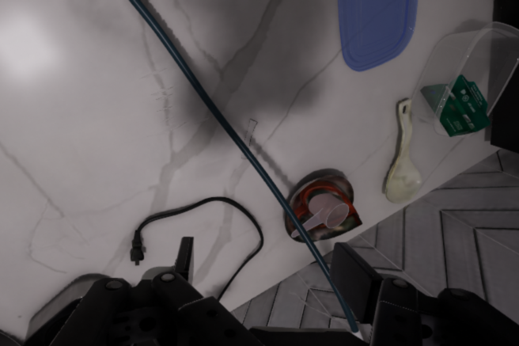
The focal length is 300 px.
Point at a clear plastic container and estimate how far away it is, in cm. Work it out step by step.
Pixel: (471, 55)
Edge pixels: (430, 56), (501, 94)
Apparent span = √((501 - 430)² + (94 - 56)²) = 81 px
Actual span ≈ 12.2 cm
Distance = focal length × actual span / apparent span = 300 × 12.2 / 81 = 45.2 cm
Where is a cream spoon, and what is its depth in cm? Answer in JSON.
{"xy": [404, 184], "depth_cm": 57.1}
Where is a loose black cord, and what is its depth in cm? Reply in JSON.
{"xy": [138, 252], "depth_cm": 44.3}
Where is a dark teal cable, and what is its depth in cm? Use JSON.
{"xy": [312, 248], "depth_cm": 36.2}
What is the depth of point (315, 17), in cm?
38.3
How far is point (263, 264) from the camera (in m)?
0.569
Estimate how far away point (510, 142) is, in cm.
54.5
